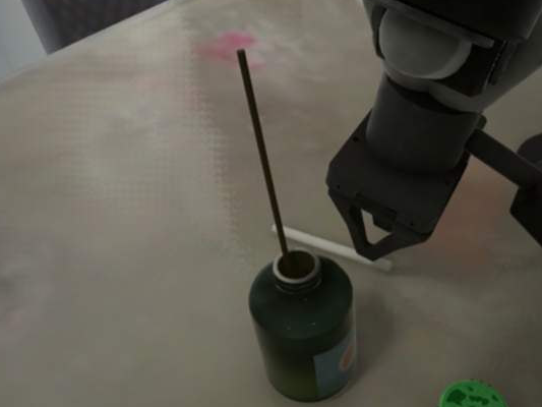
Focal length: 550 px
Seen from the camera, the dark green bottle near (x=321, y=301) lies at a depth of 0.294 m.
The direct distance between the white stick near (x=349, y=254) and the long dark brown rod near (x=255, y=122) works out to 0.201 m.
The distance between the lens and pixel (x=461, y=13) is 0.149 m.
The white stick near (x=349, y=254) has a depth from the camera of 0.422 m.
